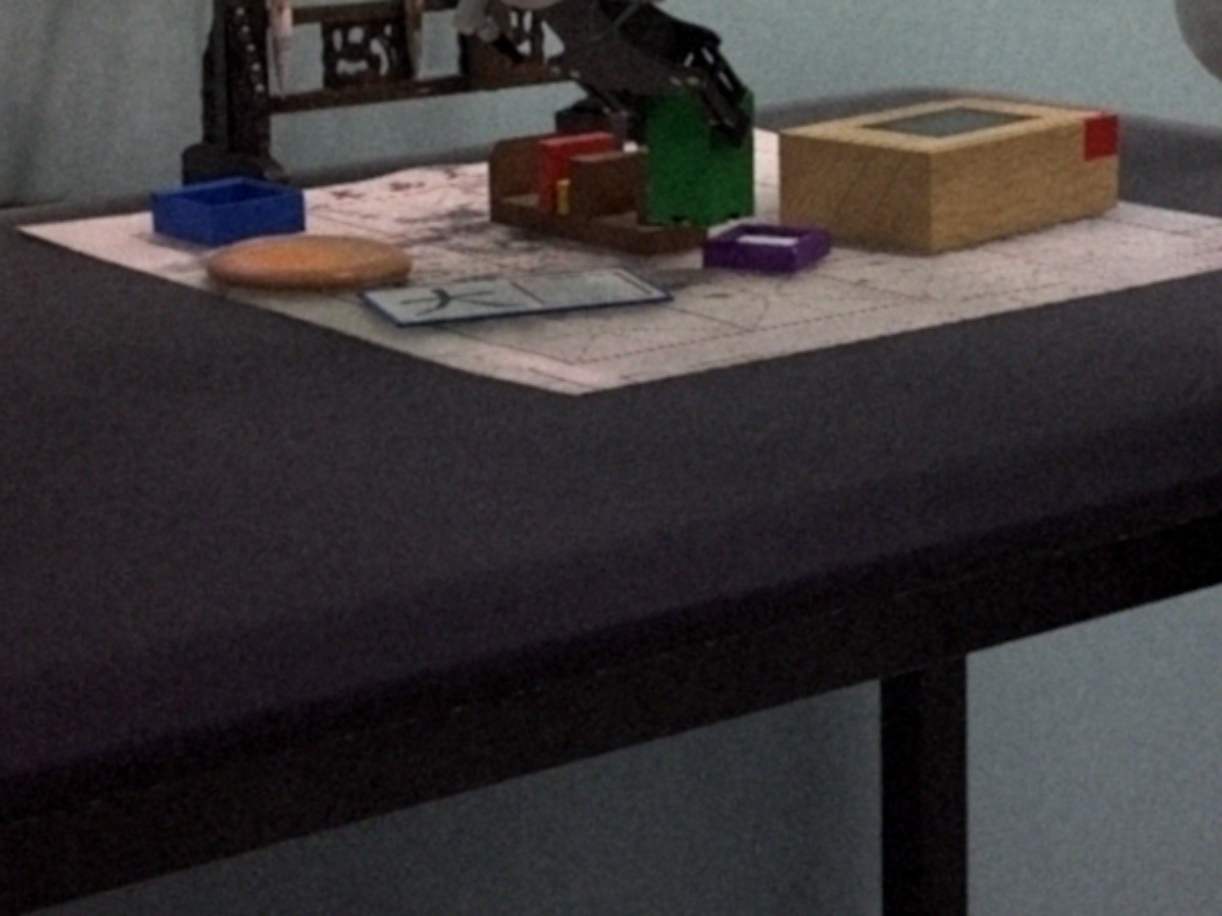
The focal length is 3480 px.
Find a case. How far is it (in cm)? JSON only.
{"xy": [1031, 172], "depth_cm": 180.8}
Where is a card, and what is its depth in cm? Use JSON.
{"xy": [480, 307], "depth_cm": 163.4}
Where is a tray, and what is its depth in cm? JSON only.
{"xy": [256, 202], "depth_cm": 180.7}
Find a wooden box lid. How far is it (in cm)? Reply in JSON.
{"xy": [984, 123], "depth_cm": 183.1}
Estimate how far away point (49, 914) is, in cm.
207.9
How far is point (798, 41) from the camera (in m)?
2.336
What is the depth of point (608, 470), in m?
1.366
